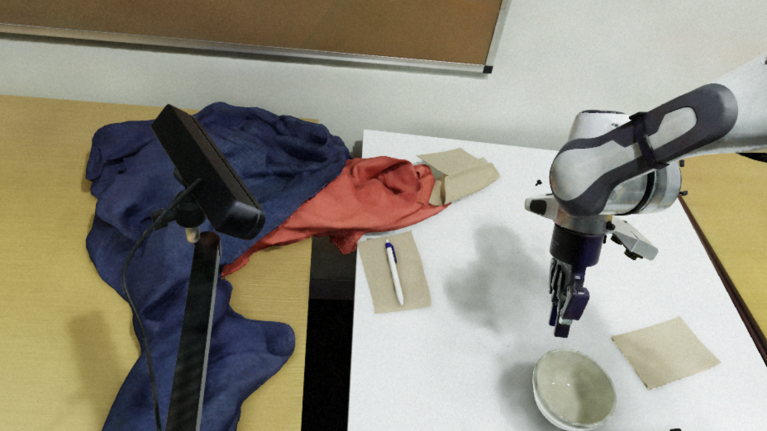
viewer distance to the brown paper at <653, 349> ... 106 centimetres.
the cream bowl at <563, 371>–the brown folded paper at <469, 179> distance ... 46 centimetres.
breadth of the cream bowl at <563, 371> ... 13 centimetres.
